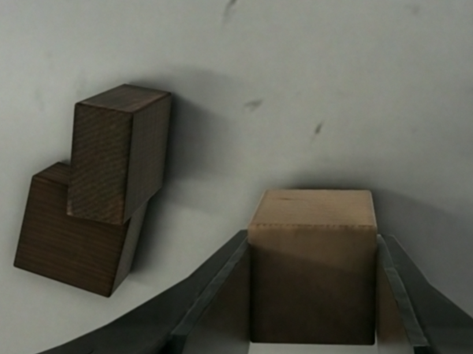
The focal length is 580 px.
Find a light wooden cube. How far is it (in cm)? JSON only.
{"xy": [297, 228], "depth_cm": 13.3}
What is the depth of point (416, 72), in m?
0.162
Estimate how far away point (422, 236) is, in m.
0.173
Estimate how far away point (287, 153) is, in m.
0.170
